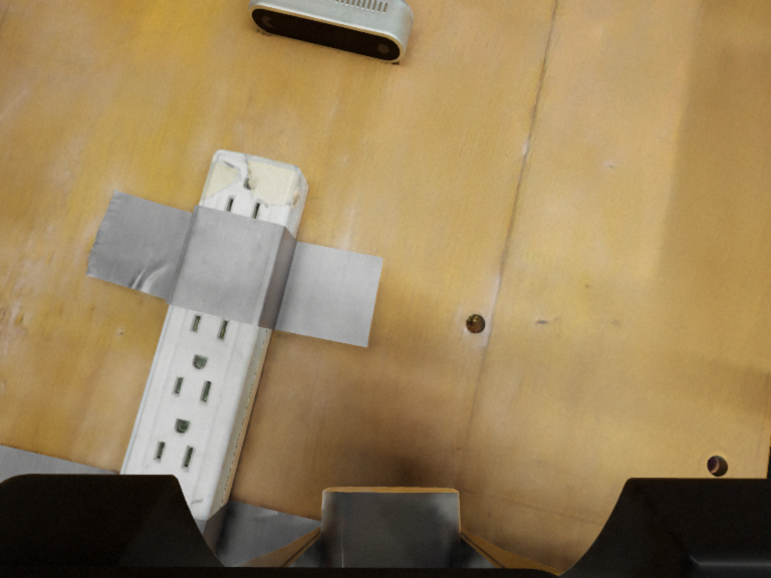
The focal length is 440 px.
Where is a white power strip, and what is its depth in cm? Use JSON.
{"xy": [207, 421], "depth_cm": 19.4}
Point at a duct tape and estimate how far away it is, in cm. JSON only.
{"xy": [236, 269], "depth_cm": 20.1}
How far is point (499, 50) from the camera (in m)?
0.24
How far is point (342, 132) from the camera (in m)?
0.24
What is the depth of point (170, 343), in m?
0.20
